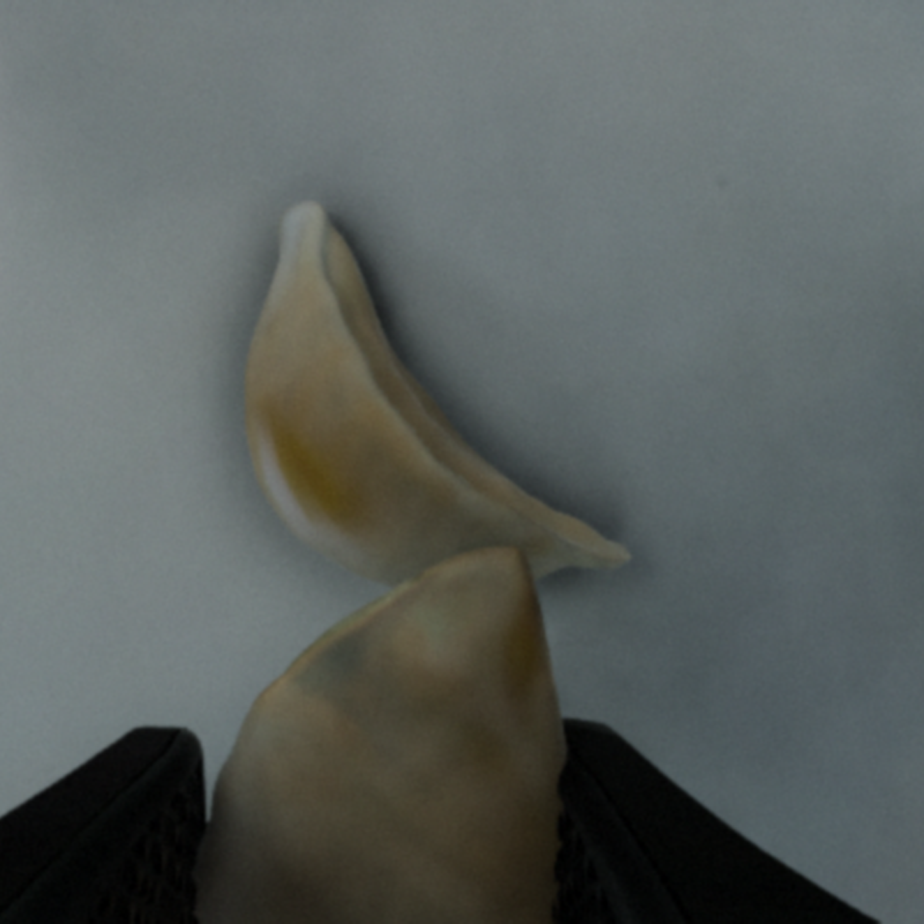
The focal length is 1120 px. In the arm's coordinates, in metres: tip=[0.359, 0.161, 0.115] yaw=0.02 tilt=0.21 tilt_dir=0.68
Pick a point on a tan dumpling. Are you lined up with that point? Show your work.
Tan dumpling: pixel (412, 470)
Going straight down, the gripper lands at: (321, 660)
Gap right in the picture ~ 0.008 m
Gap up in the picture ~ 0.028 m
Picture right, in the arm's axes = (cos(yaw), sin(yaw)) = (cos(0.02), sin(0.02)) = (1.000, 0.020)
Picture up, in the arm's axes = (-sin(yaw), cos(yaw)) = (-0.020, 1.000)
Move = gap right * picture right + gap up * picture up = 0.008 * (1.000, 0.020) + 0.028 * (-0.020, 1.000) = (0.007, 0.028) m
New position = tip + move = (0.359, 0.161) + (0.007, 0.028) = (0.366, 0.189) m
Distance to move = sqrt(0.007**2 + 0.028**2) = 0.029 m
Lined up (within 0.02 m)? 0.029 >= 0.02, so no
